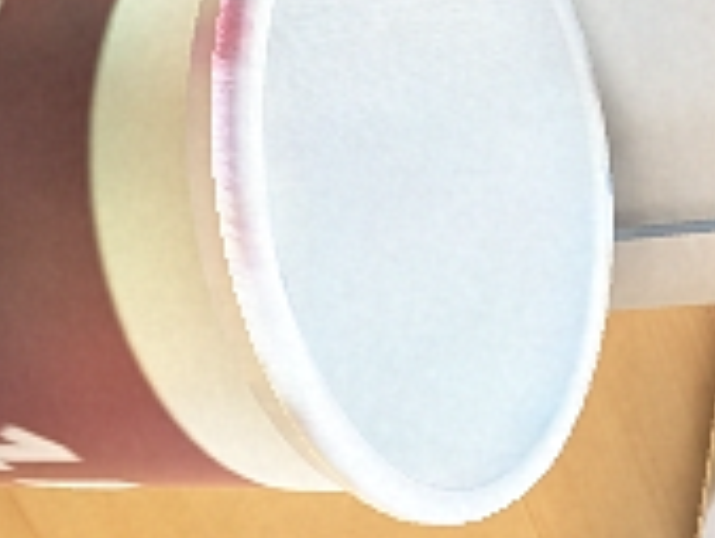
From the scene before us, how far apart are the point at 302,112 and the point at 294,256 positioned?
0.107ft

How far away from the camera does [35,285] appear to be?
1.036 feet

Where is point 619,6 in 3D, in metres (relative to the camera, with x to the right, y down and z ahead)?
(0.054, -0.054, 0.376)

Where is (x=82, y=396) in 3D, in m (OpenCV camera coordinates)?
(-0.047, 0.022, 0.324)

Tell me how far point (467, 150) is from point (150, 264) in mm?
116

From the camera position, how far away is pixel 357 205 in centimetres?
41.3

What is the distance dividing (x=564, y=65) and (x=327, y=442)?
4.80 inches

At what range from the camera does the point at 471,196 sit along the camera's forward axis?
0.399 metres

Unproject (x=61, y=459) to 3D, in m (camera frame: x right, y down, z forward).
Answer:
(-0.054, 0.035, 0.346)

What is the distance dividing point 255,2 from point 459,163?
122mm

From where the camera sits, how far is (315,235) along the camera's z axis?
1.372 feet

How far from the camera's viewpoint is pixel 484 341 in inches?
15.18

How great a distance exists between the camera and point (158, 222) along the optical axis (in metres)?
0.298

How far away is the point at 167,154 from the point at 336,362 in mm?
115

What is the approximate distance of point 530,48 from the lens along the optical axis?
0.384 m

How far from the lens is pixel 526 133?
39.2 centimetres

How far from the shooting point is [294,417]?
294 millimetres
